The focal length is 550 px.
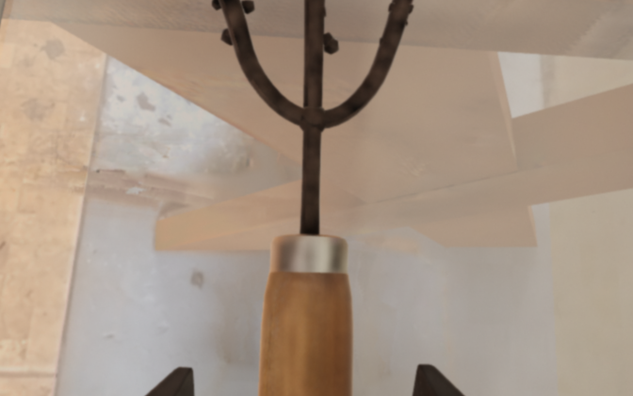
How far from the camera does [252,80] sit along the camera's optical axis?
0.420 ft

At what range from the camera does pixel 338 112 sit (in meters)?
0.130

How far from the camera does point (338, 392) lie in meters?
0.114

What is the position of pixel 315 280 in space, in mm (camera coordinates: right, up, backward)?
(0, -17, -116)

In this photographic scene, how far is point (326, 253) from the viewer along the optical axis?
11.8 cm

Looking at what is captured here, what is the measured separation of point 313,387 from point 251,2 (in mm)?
88

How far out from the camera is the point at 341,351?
0.116 m

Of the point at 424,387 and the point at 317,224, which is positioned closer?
the point at 424,387

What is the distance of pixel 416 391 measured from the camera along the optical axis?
10.7 centimetres

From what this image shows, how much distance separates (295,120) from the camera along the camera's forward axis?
5.07 inches

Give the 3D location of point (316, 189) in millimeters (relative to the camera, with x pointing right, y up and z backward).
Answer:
(0, 2, -127)

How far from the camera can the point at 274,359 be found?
0.377 ft

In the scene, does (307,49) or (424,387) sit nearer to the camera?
(424,387)

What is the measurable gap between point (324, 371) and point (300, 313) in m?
0.012

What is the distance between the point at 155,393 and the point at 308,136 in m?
0.063
